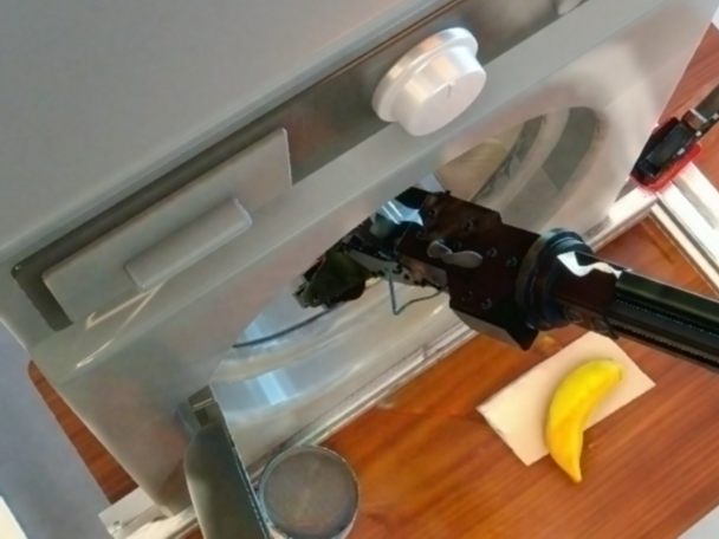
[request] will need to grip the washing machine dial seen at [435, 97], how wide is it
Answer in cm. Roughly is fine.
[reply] About 5 centimeters, judging by the image.
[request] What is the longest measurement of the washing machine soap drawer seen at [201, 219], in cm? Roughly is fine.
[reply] I'd put the washing machine soap drawer seen at [201, 219] at 10 centimeters.
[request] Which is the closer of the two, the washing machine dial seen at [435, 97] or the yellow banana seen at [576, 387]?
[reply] The washing machine dial is the nearer one.
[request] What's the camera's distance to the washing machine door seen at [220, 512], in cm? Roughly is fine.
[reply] Its depth is about 54 centimeters.
